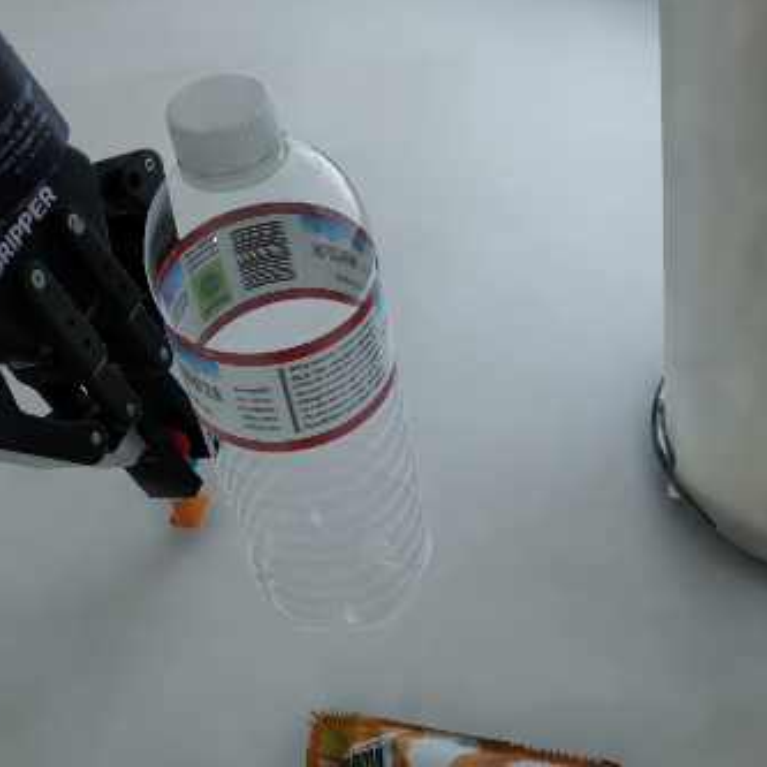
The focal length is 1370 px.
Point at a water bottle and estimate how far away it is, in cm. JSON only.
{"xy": [302, 286], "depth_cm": 34.9}
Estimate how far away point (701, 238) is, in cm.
37.2
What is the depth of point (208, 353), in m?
0.366
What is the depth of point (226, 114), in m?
0.339
